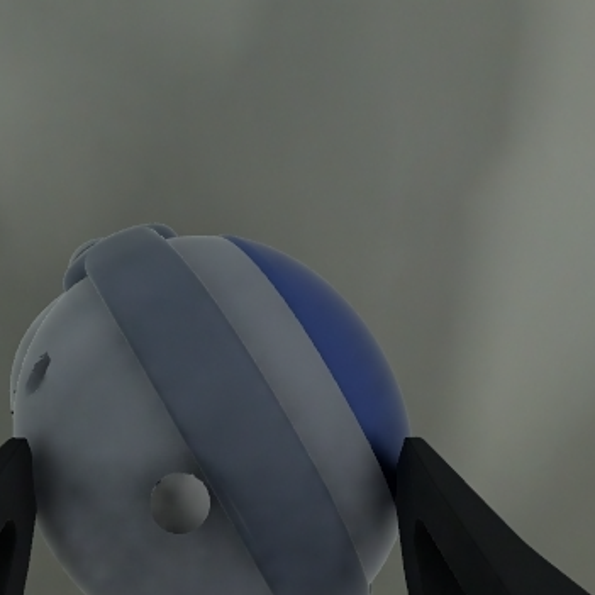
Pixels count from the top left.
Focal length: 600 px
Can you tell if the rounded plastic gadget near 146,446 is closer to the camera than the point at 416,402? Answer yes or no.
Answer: Yes.
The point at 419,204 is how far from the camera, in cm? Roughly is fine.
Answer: 30 centimetres.
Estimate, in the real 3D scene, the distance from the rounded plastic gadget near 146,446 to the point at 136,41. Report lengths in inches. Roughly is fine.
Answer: 10 inches.
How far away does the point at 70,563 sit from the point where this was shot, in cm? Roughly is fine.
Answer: 11 centimetres.
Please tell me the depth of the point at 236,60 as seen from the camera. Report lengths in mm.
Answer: 299 millimetres.
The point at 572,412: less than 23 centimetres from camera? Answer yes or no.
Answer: No.
